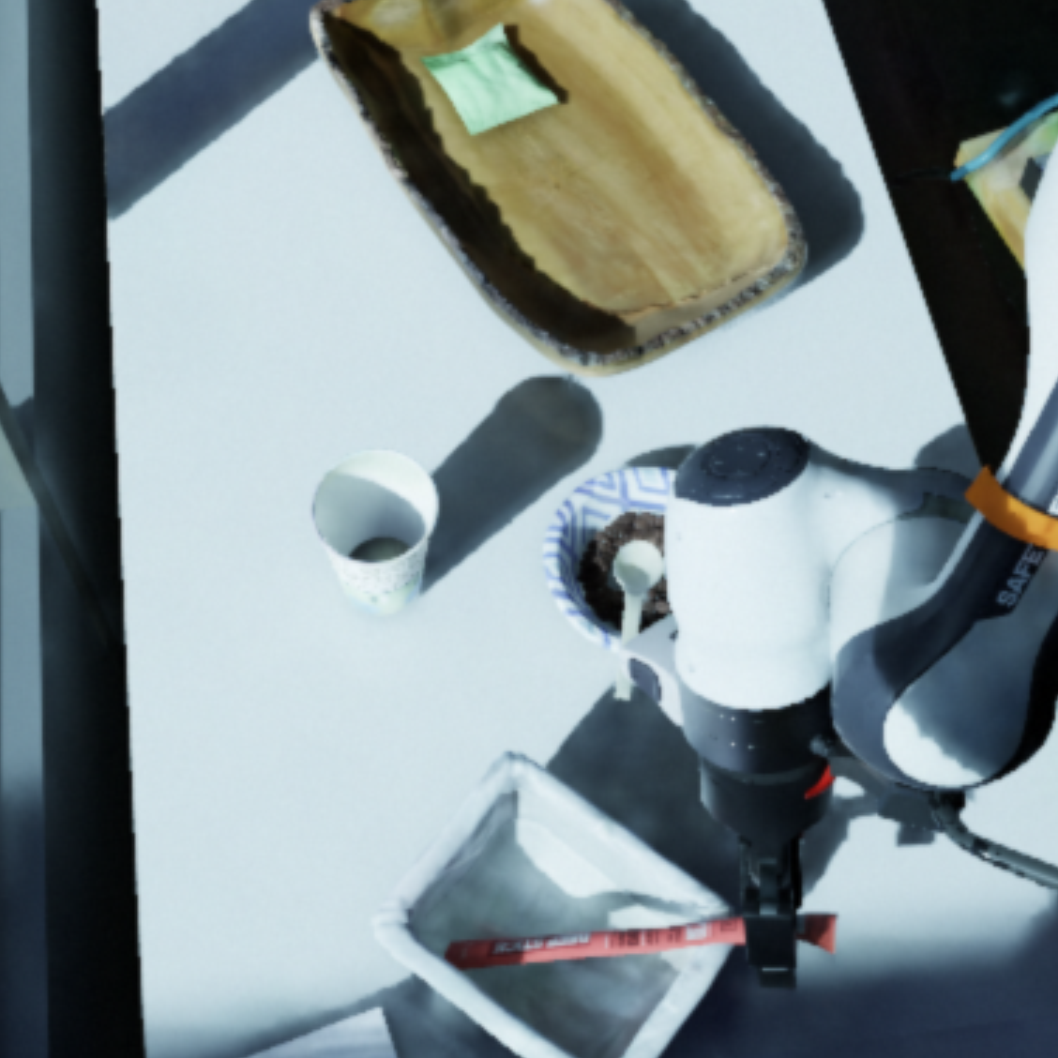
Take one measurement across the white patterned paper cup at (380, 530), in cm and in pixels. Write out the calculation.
True size: about 8.4 cm
Edges: (309, 512), (427, 543)
Size in pixels = sqrt((427 - 309)^2 + (543 - 512)^2) = 122 px
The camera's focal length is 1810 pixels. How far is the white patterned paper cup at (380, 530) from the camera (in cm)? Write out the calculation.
Depth = focal length * true size / size in pixels = 1810 * 8.4 / 122 = 124.6 cm
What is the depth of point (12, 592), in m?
1.670
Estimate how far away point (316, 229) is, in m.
1.509
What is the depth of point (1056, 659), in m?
0.816
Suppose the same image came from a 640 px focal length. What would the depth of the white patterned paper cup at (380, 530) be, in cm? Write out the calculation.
Depth = focal length * true size / size in pixels = 640 * 8.4 / 122 = 44.1 cm
